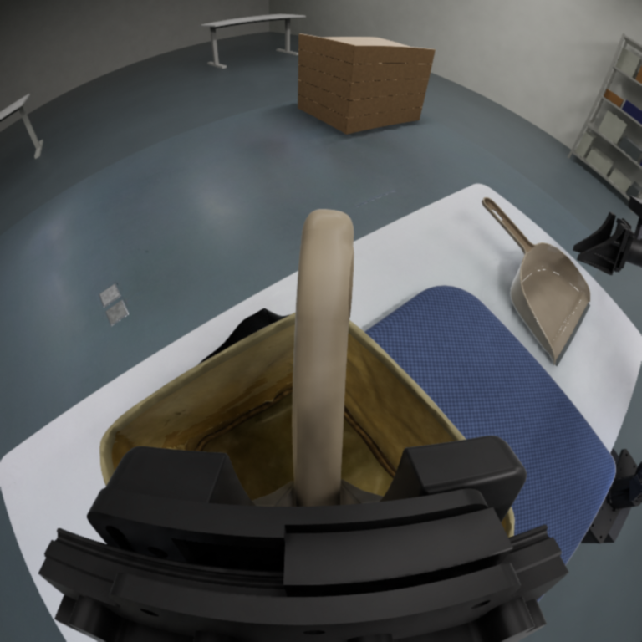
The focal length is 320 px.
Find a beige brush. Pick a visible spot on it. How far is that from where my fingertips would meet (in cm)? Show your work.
Where the fingertips would meet: pixel (315, 487), depth ≈ 14.5 cm
Beige brush: pixel (327, 398), depth ≈ 11.8 cm
Forward = object depth - fingertip depth = 11.8 - 14.5 = -2.7 cm
Right of the fingertips ≈ 0.5 cm
Down from the fingertips ≈ -5.4 cm
Total distance = √(forward² + right² + down²) = √((-2.7)² + 0.5² + (-5.4)²) = 6.1 cm
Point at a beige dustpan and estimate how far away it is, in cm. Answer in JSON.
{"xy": [558, 298], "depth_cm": 51.1}
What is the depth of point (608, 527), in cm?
32.5
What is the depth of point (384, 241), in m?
0.555
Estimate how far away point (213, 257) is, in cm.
146.3
